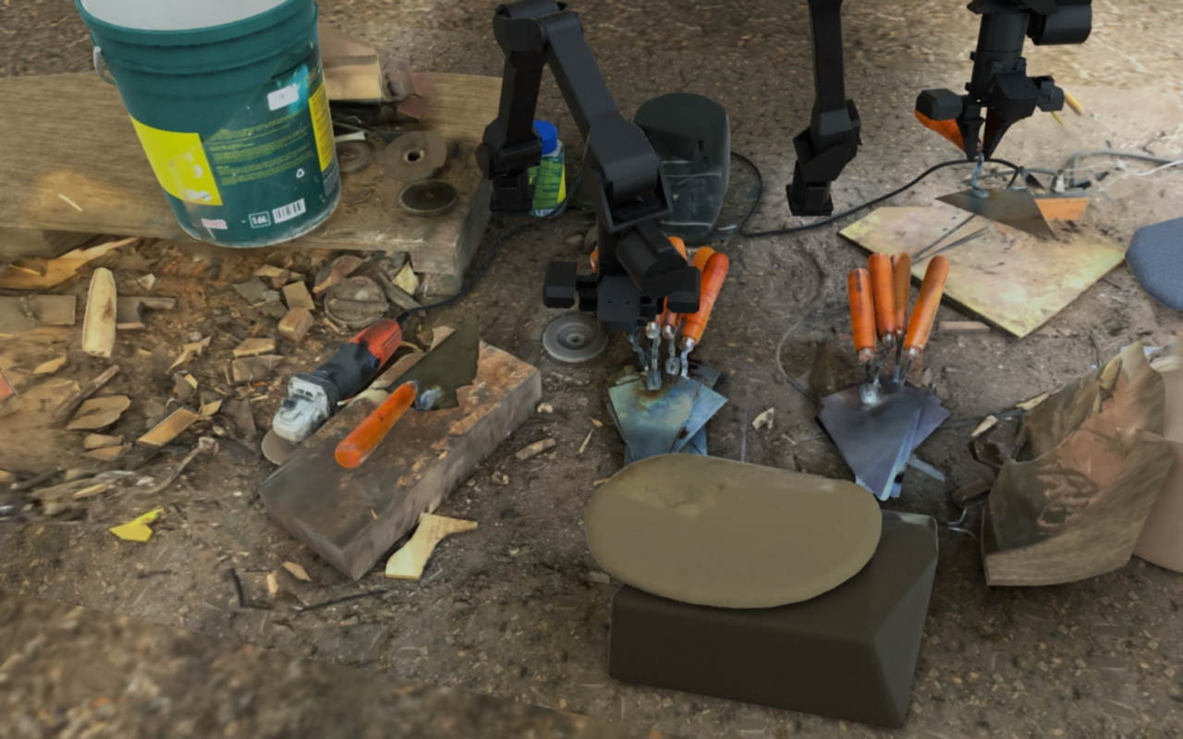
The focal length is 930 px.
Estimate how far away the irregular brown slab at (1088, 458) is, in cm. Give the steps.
Real size ≈ 30.3 cm
Opposite edges: (1034, 585), (1139, 340)
Apparent size = √((1139 - 1034)² + (585 - 340)²) = 267 px
Distance from the camera = focal length × real size / apparent size = 930 × 30.3 / 267 = 105.5 cm
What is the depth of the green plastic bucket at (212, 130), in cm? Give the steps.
Real size ≈ 26.2 cm
Opposite edges: (135, 127), (328, 102)
Apparent size = √((328 - 135)² + (127 - 102)²) = 195 px
Distance from the camera = focal length × real size / apparent size = 930 × 26.2 / 195 = 125.0 cm
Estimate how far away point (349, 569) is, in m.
1.078
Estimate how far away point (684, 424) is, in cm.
120.5
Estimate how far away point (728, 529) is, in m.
0.972
